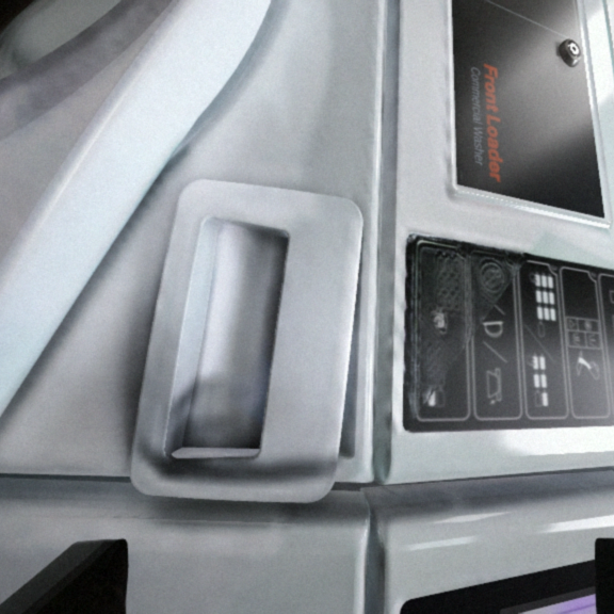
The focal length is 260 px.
Operator: What does the arm have to do, in the gripper's frame, to bring its fingertips to pixel (71, 76)?
Robot: left 116mm, up 147mm, forward 46mm
Operator: Give the lateral move that would center the gripper on pixel (208, 496).
Robot: left 65mm
Operator: tcp to pixel (208, 496) along the approach axis, how far
Robot: 59mm
